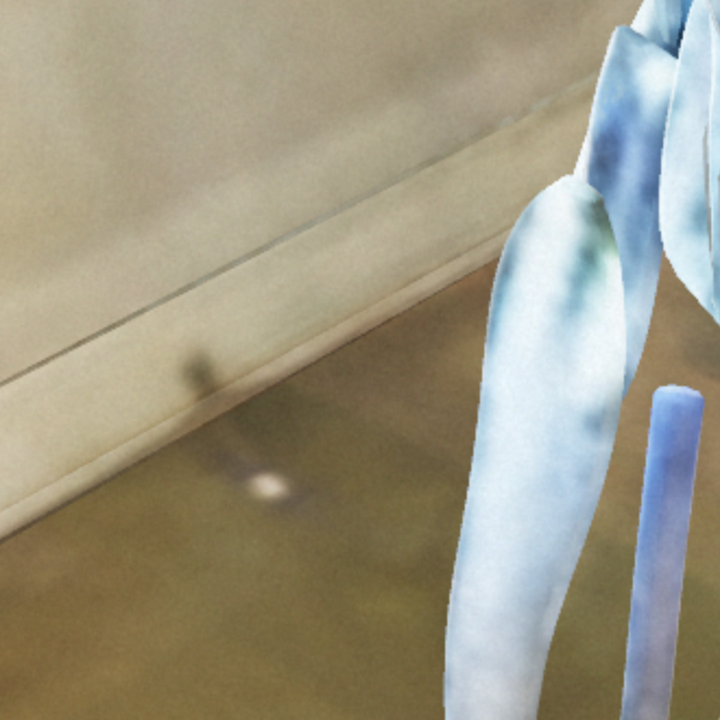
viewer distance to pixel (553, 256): 0.311 m
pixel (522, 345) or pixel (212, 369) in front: Pixel (522, 345)
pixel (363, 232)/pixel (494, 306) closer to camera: Pixel (494, 306)
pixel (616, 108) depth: 0.341 m
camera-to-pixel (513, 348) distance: 0.319 m
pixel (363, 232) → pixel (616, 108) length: 0.623 m
